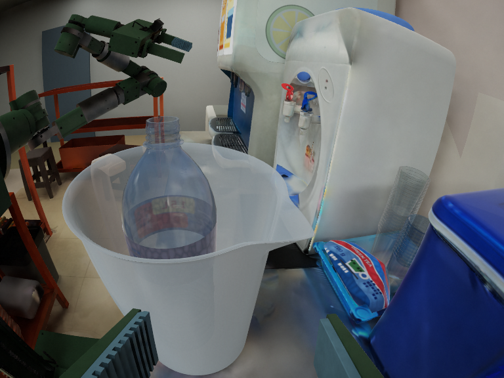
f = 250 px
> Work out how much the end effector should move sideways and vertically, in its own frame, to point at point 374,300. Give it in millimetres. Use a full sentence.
Aligning the claw with point 374,300 in gripper coordinates takes 211 mm to the right and 134 mm down.
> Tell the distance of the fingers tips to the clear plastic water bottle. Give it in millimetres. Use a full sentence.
The distance separating the clear plastic water bottle from the fingertips is 131 mm.
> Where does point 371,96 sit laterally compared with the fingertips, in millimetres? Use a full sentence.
The side offset from the fingertips to point 371,96 works out to 208 mm to the right.
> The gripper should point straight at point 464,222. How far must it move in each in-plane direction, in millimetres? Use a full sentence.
In the plane normal to the approach direction, the tool must move to align with point 464,222 by 217 mm to the right and 22 mm up.
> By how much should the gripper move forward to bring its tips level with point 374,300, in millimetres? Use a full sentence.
Along the gripper's pointing direction, point 374,300 lies ahead of the fingertips by 266 mm.
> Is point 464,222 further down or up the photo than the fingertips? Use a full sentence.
Point 464,222 is further up in the photo.
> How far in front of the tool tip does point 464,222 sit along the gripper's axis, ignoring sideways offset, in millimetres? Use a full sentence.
The fingertips would come level with point 464,222 after a forward move of 100 mm.
